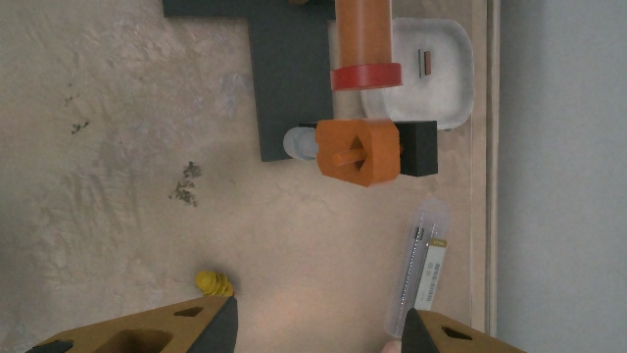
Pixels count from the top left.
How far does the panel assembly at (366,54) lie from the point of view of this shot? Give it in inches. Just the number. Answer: 5
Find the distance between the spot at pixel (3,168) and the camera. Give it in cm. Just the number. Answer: 22
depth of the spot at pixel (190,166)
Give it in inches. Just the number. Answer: 10
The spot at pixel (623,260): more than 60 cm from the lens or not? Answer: No.
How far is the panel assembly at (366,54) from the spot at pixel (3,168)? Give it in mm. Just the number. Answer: 224
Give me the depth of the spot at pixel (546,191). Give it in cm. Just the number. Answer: 39
